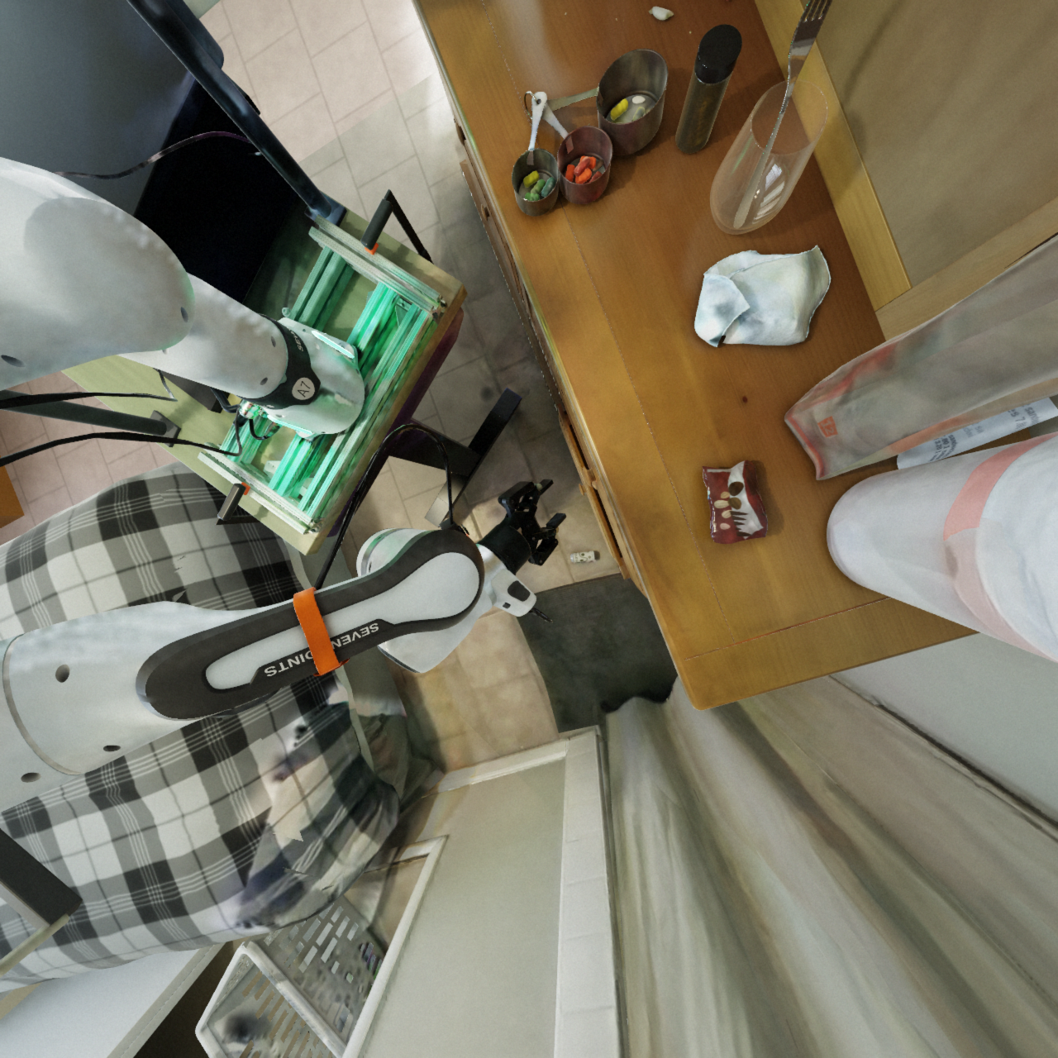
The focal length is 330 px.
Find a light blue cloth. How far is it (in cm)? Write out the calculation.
Pixel: (793, 282)
Edges: (698, 303), (825, 293)
Span in pixels = √((825 - 698)² + (303 - 293)²) = 127 px
Actual span ≈ 16.2 cm
Depth = focal length · actual span / span in pixels = 330 · 16.2 / 127 = 42.1 cm
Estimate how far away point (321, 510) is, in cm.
62.9
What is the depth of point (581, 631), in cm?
136.8
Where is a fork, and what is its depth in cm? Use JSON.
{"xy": [800, 40], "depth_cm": 30.3}
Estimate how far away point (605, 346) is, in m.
0.465
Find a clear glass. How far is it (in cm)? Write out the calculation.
Pixel: (750, 195)
Edges: (735, 139), (801, 174)
Span in pixels = √((801 - 735)² + (174 - 139)²) = 75 px
Actual span ≈ 8.0 cm
Depth = focal length · actual span / span in pixels = 330 · 8.0 / 75 = 35.2 cm
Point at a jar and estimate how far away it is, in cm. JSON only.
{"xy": [689, 132], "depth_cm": 41.1}
